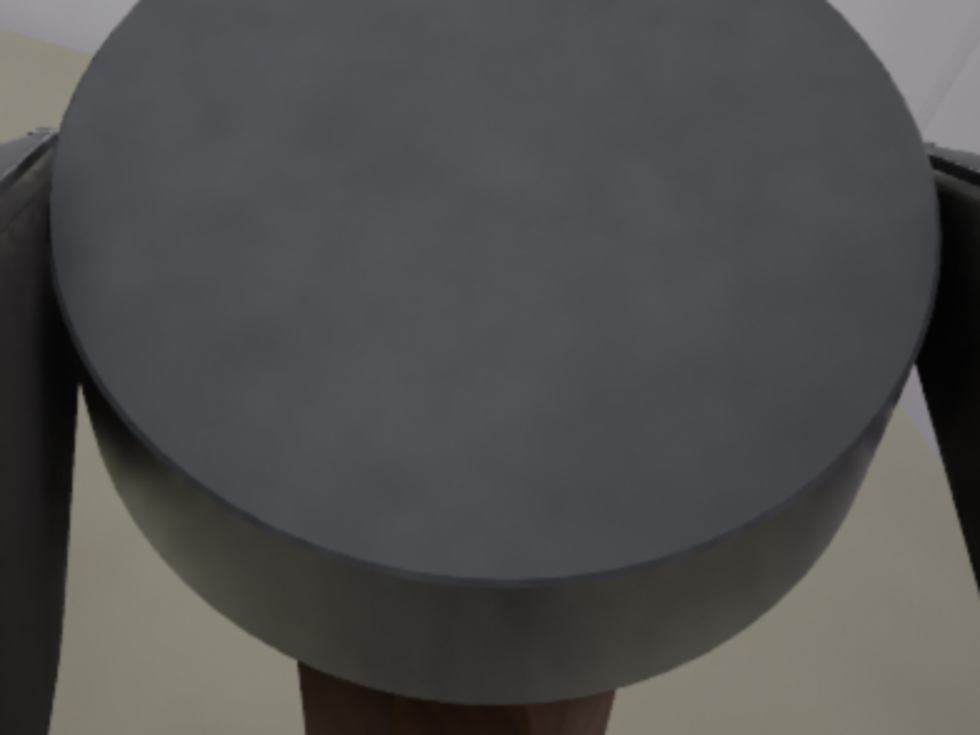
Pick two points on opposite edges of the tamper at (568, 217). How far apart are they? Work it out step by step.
Actual size ≈ 4.9 cm
Endpoints: (145, 535), (842, 12)
Size in the image = √((842 - 145)² + (535 - 12)²) = 871 px
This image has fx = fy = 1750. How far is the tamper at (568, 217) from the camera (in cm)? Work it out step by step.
Distance from the camera = focal length · actual size / size in the image = 1750 · 4.9 / 871 = 9.8 cm
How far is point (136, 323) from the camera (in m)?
0.090
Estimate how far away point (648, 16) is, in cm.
10.2
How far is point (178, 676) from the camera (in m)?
0.423
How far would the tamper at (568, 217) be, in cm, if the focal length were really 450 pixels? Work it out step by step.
Distance from the camera = focal length · actual size / size in the image = 450 · 4.9 / 871 = 2.5 cm
